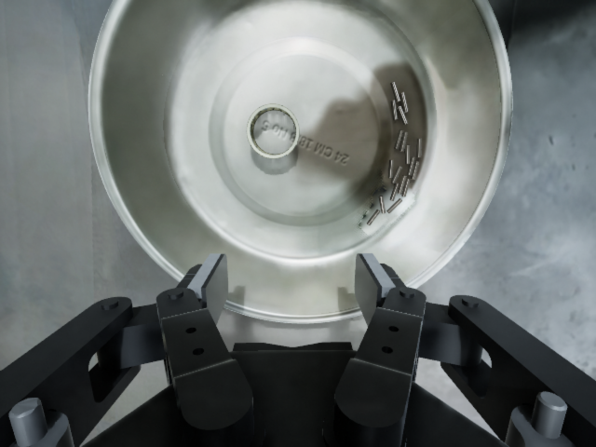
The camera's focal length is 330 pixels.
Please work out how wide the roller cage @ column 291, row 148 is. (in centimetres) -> About 3.3 cm, judging by the image.
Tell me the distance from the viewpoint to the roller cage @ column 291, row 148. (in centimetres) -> I'd say 20.9 cm.
